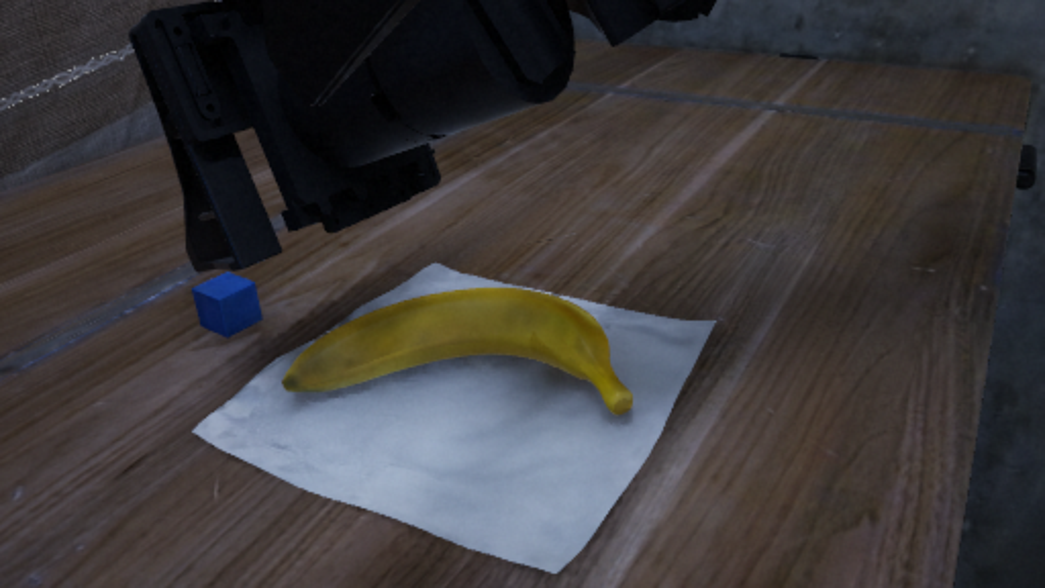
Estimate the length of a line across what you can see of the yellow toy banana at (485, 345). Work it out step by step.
True size ~ 14.1 cm
Edge pixels: (326, 334), (609, 354)
Size in the image = sqrt((609 - 326)**2 + (354 - 334)**2) = 284 px
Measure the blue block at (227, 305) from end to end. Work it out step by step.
True size ~ 3.8 cm
Edge pixels: (220, 274), (235, 334)
Size in the image = sqrt((235 - 220)**2 + (334 - 274)**2) = 62 px
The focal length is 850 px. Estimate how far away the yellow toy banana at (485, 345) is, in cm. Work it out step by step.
Distance = focal length * true size / size in the image = 850 * 14.1 / 284 = 42.2 cm
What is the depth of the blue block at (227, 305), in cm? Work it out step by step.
Distance = focal length * true size / size in the image = 850 * 3.8 / 62 = 52.1 cm
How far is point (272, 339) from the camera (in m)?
0.484
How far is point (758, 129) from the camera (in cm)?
79.0
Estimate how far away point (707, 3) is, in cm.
27.5
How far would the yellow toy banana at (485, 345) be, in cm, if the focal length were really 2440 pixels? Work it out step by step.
Distance = focal length * true size / size in the image = 2440 * 14.1 / 284 = 121.1 cm
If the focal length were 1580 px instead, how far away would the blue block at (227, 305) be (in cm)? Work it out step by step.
Distance = focal length * true size / size in the image = 1580 * 3.8 / 62 = 96.8 cm
